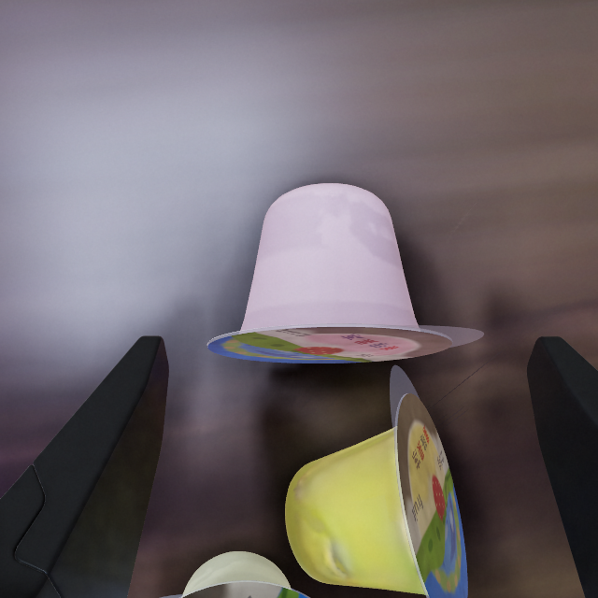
How far back from the lens is the pink jelly cup @ (312, 232)? 0.122 meters
What depth does the camera see the yellow jelly cup @ (386, 517) at? 0.127 meters
distance camera pixel (264, 102) 0.144 meters
Estimate, in the real 3D scene, the distance from the yellow jelly cup @ (386, 517) to the pink jelly cup @ (312, 232). 0.058 meters
distance camera pixel (346, 471) 0.138 meters
